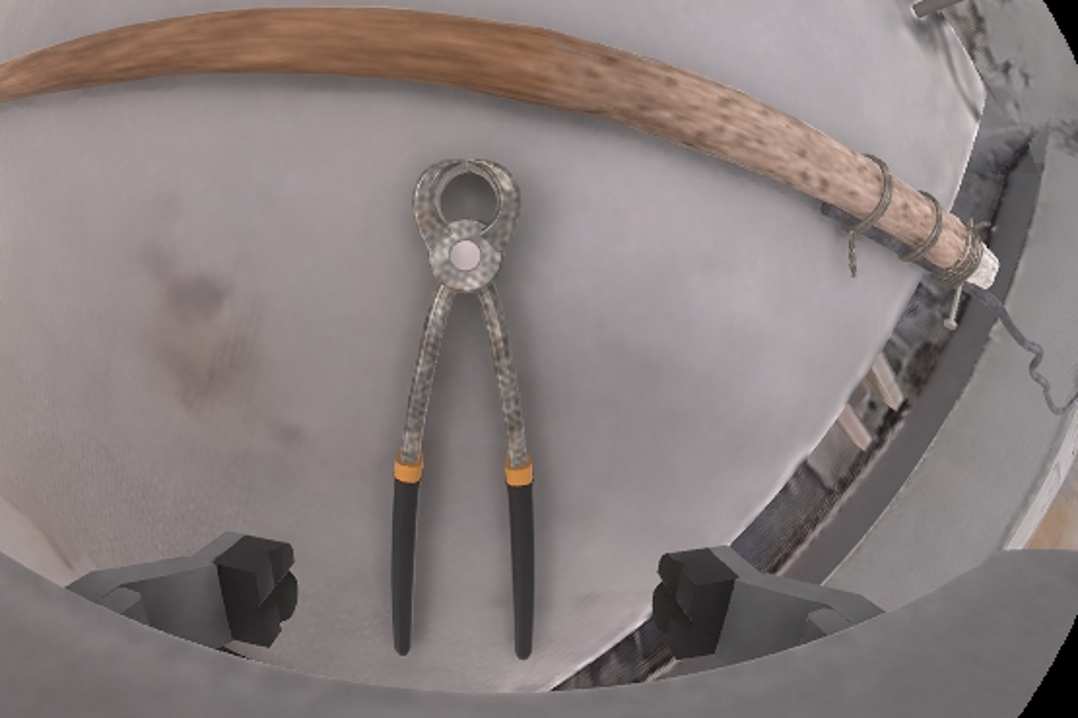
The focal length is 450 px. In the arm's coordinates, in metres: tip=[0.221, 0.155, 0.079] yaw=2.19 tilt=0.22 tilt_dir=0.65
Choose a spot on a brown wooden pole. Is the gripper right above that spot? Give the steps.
Brown wooden pole: pixel (511, 59)
Spot straight below the gripper: (479, 430)
Offset right in the picture ~ 0.006 m
Offset up in the picture ~ 0.121 m
Picture right, in the arm's axes = (cos(yaw), sin(yaw)) = (cos(2.19), sin(2.19)) = (-0.580, 0.814)
Picture up, in the arm's axes = (-sin(yaw), cos(yaw)) = (-0.814, -0.580)
Move = offset right * picture right + offset up * picture up = 0.006 * (-0.580, 0.814) + 0.121 * (-0.814, -0.580) = (-0.102, -0.065) m
Goal = tip + move = (0.221, 0.155) + (-0.102, -0.065) = (0.119, 0.090) m
Length of the move = sqrt((-0.102)**2 + (-0.065)**2) = 0.121 m
Lined up (within 0.02 m)? 0.121 >= 0.02, so no
